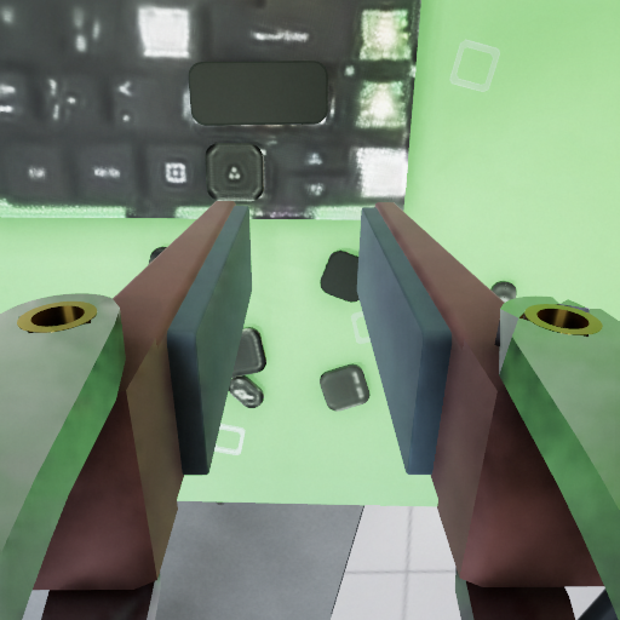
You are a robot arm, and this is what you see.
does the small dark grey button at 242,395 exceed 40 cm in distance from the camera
No

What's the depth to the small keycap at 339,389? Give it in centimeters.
The small keycap at 339,389 sits about 17.4 cm away.

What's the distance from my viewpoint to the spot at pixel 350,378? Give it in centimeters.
About 17.3 cm.

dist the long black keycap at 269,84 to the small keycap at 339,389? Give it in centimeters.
Roughly 10.0 cm in a straight line.

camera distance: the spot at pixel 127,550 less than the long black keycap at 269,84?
Yes

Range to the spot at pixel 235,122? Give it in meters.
That's 0.144 m.

